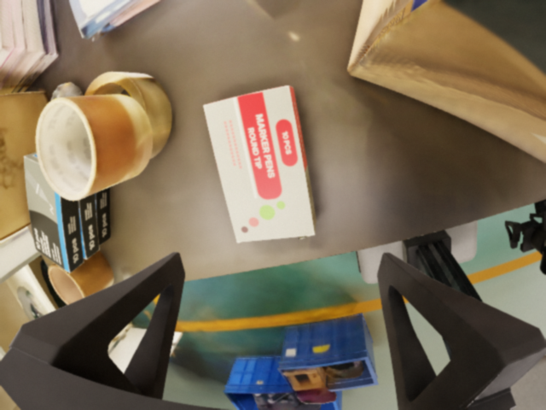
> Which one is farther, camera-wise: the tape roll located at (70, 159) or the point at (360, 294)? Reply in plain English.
The more distant is the point at (360, 294).
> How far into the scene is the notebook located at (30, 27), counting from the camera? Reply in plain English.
It's about 21.0 centimeters away.
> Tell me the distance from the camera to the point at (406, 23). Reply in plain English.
It's 7.0 centimeters away.
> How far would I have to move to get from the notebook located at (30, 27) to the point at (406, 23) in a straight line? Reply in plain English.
I'd say 42.4 centimeters.
